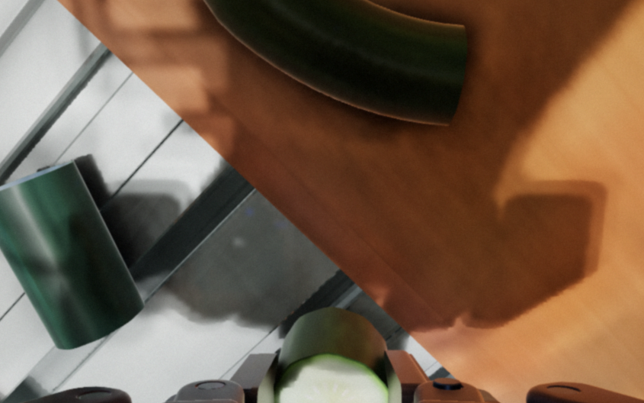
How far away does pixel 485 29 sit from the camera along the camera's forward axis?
135mm

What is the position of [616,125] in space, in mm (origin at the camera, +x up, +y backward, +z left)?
(20, -141, -79)

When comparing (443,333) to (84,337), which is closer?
(84,337)

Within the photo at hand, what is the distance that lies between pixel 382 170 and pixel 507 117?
36 millimetres

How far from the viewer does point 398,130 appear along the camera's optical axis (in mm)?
143

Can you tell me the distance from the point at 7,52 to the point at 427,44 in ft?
0.359

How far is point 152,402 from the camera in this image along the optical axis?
17.5 centimetres

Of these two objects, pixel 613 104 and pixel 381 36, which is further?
pixel 613 104

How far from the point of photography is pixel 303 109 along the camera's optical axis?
14.2 centimetres

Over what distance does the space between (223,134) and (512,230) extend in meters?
0.085

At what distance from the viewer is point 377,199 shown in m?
0.149

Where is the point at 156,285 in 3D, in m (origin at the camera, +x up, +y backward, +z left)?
(-0.028, -0.177, 0.054)

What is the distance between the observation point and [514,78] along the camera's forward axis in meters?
0.138

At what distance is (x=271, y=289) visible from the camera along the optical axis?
6.39 inches

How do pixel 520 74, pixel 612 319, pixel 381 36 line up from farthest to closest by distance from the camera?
pixel 612 319
pixel 520 74
pixel 381 36

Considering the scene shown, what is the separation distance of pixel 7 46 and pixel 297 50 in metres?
0.083

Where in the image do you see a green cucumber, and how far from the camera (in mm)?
[430, 61], 115 mm

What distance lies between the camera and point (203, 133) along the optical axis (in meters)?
0.148
